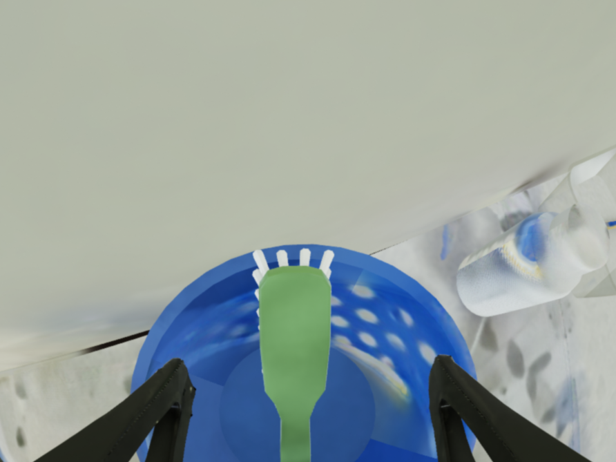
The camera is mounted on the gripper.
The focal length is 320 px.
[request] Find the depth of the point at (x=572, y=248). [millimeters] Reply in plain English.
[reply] Seen from the camera, the point at (x=572, y=248) lies at a depth of 101 mm.
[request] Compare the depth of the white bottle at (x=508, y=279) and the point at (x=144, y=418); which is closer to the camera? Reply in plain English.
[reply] Depth-wise, of the white bottle at (x=508, y=279) and the point at (x=144, y=418), the nearer is the point at (x=144, y=418).
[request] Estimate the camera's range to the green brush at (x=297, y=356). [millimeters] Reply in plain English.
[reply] The camera sees the green brush at (x=297, y=356) at a depth of 113 mm.
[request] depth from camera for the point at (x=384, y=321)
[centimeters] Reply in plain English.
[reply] The estimated depth of the point at (x=384, y=321) from the camera is 14.2 cm.
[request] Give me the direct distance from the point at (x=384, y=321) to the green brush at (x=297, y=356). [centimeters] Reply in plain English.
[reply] Measured in 3D, the distance from the point at (x=384, y=321) to the green brush at (x=297, y=356) is 4.9 cm.
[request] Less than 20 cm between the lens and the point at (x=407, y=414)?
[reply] Yes
